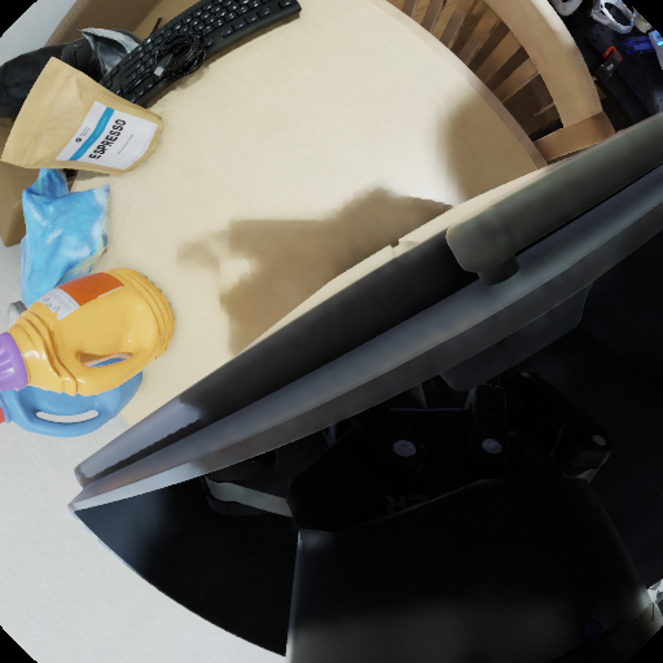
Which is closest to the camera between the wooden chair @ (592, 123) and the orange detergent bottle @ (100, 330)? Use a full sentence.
Of the orange detergent bottle @ (100, 330) and the wooden chair @ (592, 123), the one nearer the lens is the wooden chair.
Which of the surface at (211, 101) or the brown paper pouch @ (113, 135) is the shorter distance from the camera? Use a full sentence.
In this photo, of the surface at (211, 101) and the brown paper pouch @ (113, 135), the one closer to the camera is the brown paper pouch @ (113, 135).
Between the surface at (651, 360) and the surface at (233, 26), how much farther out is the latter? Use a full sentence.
Along the viewing axis, the surface at (233, 26) lies beyond the surface at (651, 360) by 15.2 cm.
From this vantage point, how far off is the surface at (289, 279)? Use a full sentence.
The distance between the camera and the surface at (289, 279) comes out to 38.9 cm.
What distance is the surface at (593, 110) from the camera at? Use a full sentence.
In this image, the depth of the surface at (593, 110) is roughly 17.2 cm.
